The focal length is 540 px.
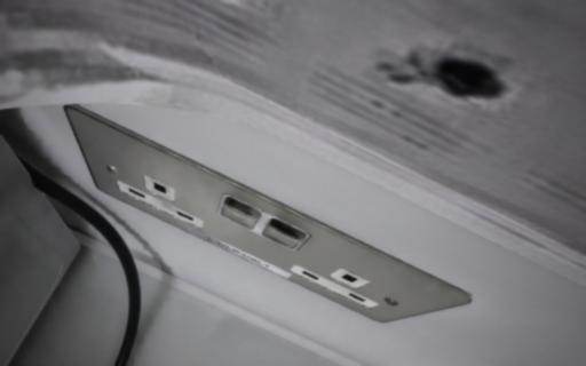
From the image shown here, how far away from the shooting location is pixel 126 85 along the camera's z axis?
0.119 metres

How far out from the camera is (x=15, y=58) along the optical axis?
108 mm

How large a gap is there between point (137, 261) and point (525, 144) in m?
0.343

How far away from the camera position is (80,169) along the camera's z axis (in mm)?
235

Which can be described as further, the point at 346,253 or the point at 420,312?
the point at 420,312

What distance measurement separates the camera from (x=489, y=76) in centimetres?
8.3

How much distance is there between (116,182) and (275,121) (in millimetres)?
120

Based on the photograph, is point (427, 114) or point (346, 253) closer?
point (427, 114)

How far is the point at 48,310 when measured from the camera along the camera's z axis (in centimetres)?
37.4

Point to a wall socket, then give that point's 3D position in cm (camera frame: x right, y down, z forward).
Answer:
(167,178), at (-4.4, -0.1, 19.0)

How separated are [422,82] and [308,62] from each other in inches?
0.84

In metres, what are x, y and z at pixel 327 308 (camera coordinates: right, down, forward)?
(0.018, 0.065, 0.280)

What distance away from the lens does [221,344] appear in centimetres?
39.1

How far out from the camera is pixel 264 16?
92mm

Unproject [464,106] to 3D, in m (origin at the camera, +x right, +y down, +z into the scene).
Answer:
(0.029, -0.013, 0.092)

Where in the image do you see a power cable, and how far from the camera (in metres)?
(133, 281), 0.314 metres

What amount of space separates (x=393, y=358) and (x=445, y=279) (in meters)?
0.177

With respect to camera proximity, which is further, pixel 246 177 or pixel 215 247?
pixel 215 247

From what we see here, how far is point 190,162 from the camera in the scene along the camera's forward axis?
16.8 cm
